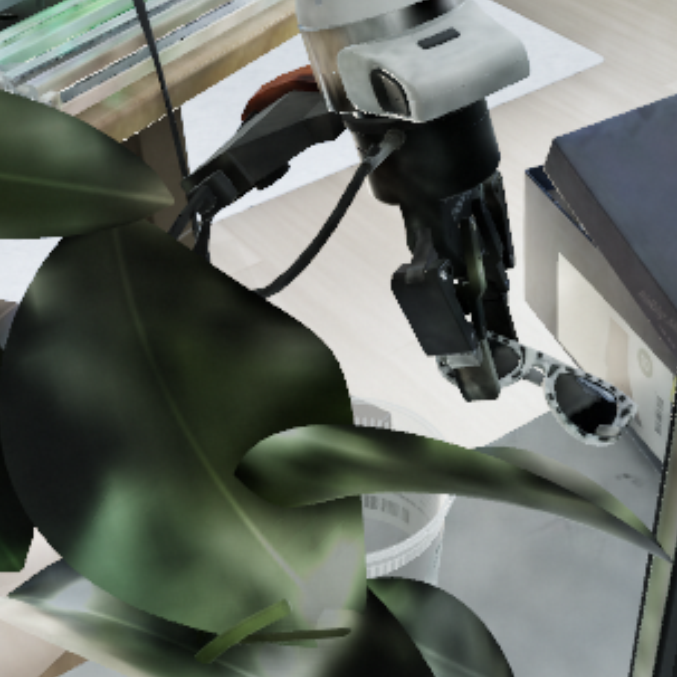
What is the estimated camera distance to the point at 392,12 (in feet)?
2.06

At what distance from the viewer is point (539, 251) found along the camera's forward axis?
37.03 inches

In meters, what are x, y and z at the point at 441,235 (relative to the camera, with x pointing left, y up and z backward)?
(-0.053, 0.053, -0.681)

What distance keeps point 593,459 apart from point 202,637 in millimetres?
552

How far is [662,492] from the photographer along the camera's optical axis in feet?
1.57

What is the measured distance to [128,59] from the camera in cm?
104.8

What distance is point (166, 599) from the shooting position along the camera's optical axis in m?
0.34

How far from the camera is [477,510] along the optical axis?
0.83 metres

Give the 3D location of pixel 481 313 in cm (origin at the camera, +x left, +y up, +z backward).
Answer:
(-7.8, 1.3, -71.5)

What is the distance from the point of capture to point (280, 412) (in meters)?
0.35

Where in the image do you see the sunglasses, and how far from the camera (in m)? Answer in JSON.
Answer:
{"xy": [590, 421], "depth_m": 0.743}

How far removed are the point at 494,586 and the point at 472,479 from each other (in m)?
0.49

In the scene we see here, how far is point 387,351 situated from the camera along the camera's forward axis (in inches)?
75.22

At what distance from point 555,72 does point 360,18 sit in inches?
78.31
